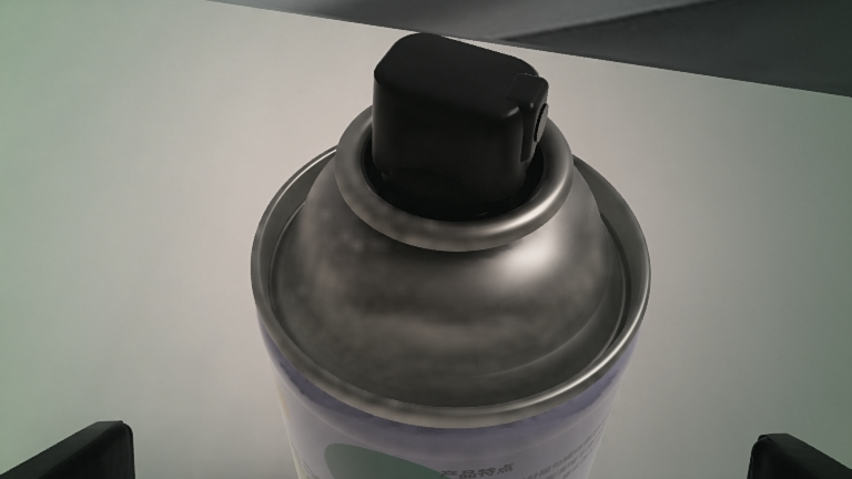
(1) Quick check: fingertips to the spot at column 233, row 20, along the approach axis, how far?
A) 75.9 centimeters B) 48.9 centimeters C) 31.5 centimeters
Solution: C
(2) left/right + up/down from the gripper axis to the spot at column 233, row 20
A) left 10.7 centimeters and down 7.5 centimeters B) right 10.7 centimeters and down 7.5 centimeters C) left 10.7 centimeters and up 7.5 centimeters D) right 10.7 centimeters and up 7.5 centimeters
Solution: C
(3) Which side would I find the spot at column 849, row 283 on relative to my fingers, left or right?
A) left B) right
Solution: B
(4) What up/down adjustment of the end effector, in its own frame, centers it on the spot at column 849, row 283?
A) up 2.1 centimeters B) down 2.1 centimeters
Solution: B
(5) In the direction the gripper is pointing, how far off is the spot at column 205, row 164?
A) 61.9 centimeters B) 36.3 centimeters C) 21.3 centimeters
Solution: C
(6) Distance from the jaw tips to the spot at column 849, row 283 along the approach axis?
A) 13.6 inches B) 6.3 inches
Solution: B
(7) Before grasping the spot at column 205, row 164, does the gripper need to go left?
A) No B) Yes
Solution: B
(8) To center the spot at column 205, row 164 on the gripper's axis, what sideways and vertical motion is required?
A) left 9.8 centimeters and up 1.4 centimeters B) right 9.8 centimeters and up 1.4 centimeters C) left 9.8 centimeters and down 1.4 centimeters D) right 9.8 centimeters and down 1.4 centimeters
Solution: A
